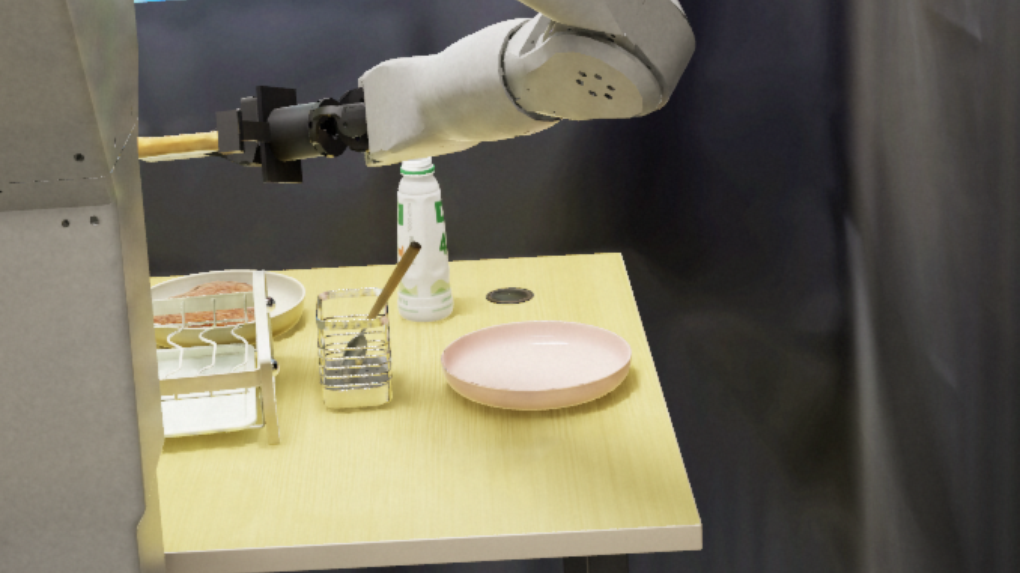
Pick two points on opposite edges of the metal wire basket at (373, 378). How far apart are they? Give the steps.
Real size: about 7.8 cm
Edge pixels: (317, 350), (391, 345)
Apparent size = sqrt((391 - 317)^2 + (350 - 345)^2) = 74 px
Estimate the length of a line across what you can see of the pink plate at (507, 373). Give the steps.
Real size: about 20.9 cm
Edge pixels: (442, 365), (630, 365)
Apparent size = 630 - 442 = 188 px
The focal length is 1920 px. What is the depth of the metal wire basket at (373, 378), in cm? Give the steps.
Distance = focal length * real size / apparent size = 1920 * 7.8 / 74 = 202.4 cm
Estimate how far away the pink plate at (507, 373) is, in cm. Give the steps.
Distance = focal length * real size / apparent size = 1920 * 20.9 / 188 = 213.4 cm
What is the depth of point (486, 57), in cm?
171.5
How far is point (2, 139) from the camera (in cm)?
141.7
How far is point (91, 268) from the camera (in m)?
1.498
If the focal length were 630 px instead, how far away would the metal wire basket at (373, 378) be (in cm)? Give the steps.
Distance = focal length * real size / apparent size = 630 * 7.8 / 74 = 66.4 cm
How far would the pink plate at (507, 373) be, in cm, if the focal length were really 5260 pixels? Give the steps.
Distance = focal length * real size / apparent size = 5260 * 20.9 / 188 = 584.8 cm
